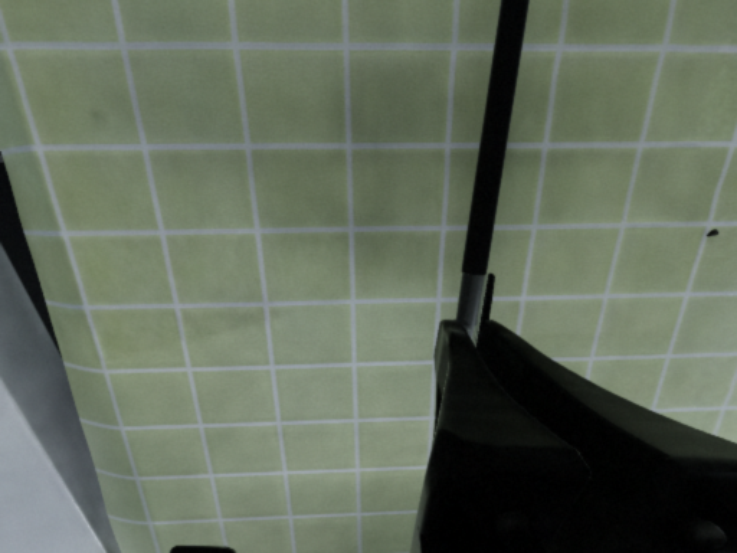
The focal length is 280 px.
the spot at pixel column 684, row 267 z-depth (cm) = 16
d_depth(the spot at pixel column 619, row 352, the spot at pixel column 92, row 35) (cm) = 5
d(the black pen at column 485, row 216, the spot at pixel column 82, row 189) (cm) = 18
